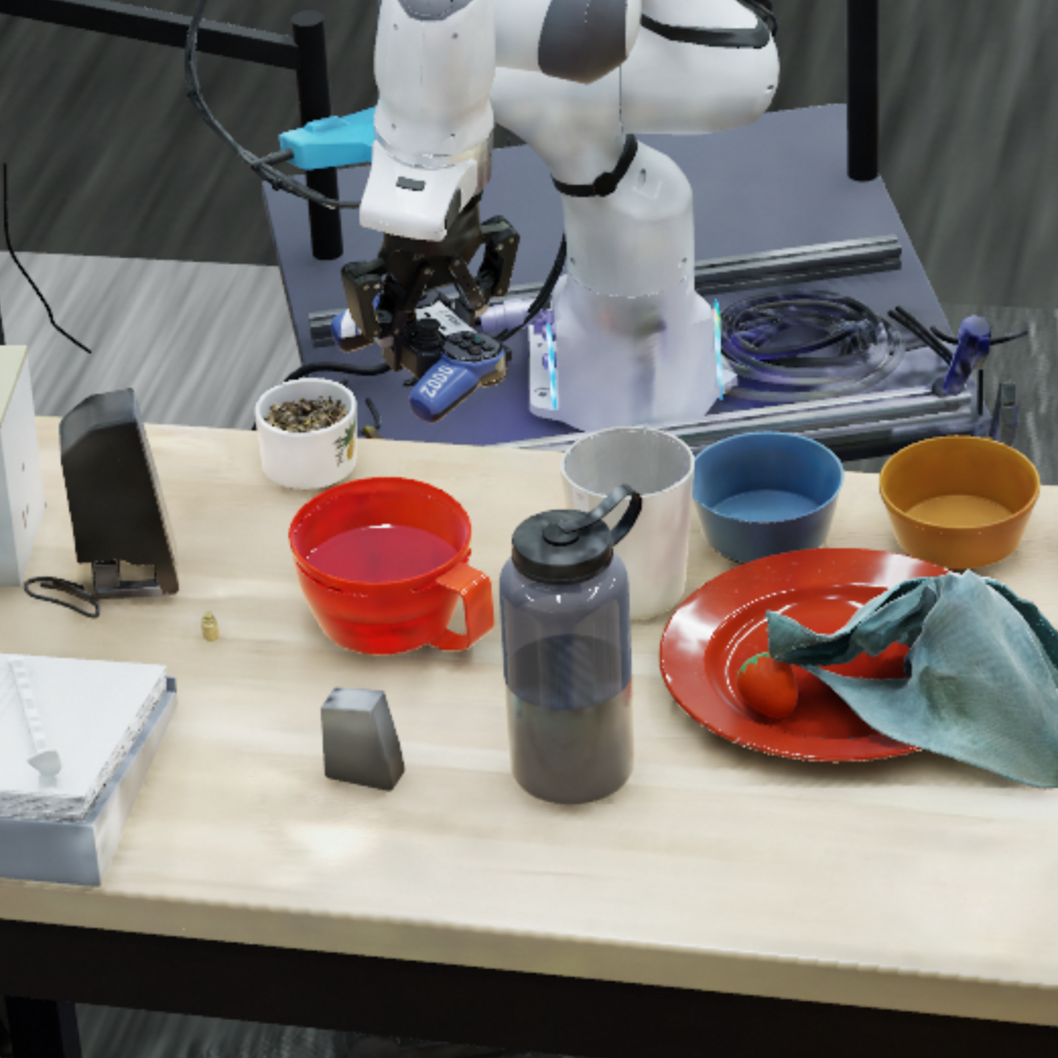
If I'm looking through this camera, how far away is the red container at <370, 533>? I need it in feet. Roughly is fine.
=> 11 ft
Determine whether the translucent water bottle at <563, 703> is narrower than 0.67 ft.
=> yep
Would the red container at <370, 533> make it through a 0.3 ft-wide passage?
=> nope
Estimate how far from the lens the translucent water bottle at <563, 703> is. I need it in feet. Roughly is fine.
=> 10 ft
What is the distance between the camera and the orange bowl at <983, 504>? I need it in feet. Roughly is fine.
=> 11 ft
